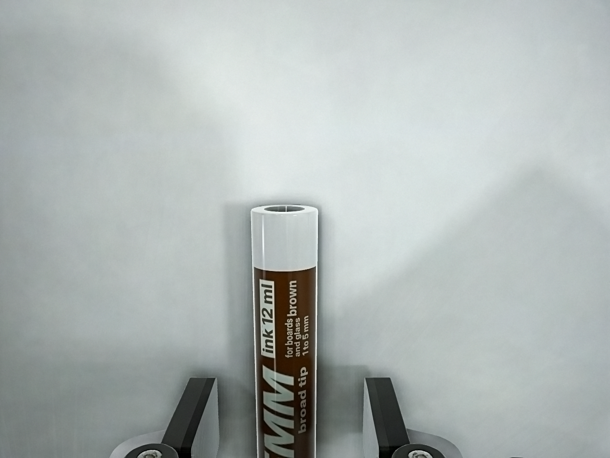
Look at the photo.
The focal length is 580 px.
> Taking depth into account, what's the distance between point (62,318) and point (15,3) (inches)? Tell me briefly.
Straight line: 3.5 inches.
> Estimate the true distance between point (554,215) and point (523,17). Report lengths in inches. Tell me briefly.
Close to 2.2 inches.
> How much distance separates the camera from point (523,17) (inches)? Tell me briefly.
Maybe 6.2 inches.
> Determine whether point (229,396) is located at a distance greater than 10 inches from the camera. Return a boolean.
False
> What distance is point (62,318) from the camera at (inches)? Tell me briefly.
6.7 inches, roughly.
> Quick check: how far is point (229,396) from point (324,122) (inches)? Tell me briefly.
Close to 3.4 inches.
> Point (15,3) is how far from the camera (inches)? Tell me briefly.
6.1 inches, roughly.
